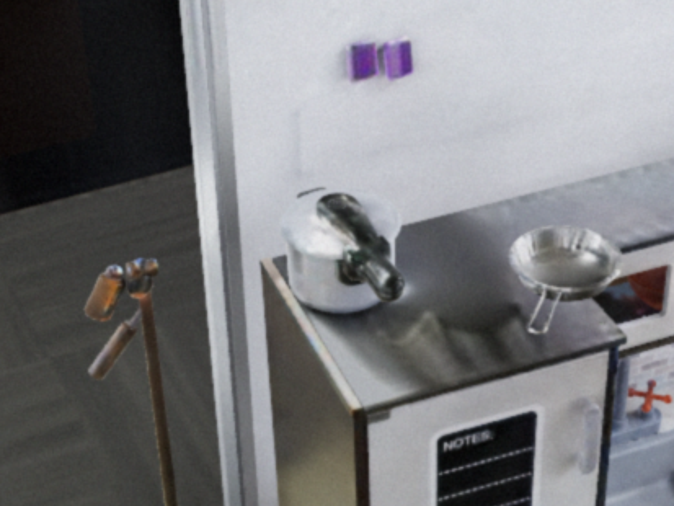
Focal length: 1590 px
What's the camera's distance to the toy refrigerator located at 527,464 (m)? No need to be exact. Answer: That's 1.7 metres.
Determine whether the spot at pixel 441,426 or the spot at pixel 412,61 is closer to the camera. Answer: The spot at pixel 441,426 is the nearer one.
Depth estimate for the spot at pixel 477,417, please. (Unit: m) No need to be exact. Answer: That's 1.7 metres.
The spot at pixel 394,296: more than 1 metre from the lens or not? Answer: Yes.
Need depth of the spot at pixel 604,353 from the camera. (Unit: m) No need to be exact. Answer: Close to 1.7 metres.
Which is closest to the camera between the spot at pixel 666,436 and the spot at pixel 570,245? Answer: The spot at pixel 570,245, it seems.
